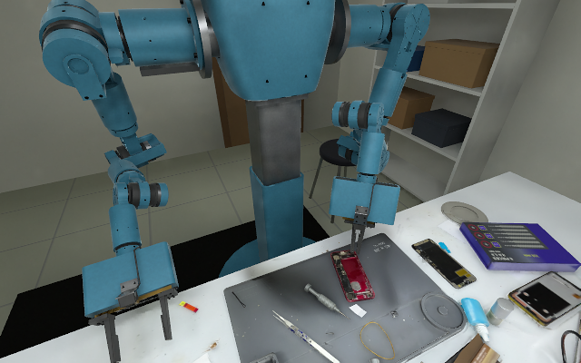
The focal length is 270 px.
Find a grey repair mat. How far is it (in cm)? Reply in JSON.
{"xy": [376, 254], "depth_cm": 69.4}
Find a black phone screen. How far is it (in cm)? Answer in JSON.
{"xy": [424, 249], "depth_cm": 70.8}
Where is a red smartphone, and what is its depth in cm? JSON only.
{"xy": [349, 271], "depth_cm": 64.8}
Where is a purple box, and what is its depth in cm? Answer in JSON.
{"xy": [513, 240], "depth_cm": 69.1}
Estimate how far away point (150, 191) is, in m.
0.597
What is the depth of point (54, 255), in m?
1.670
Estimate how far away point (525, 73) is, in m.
1.489
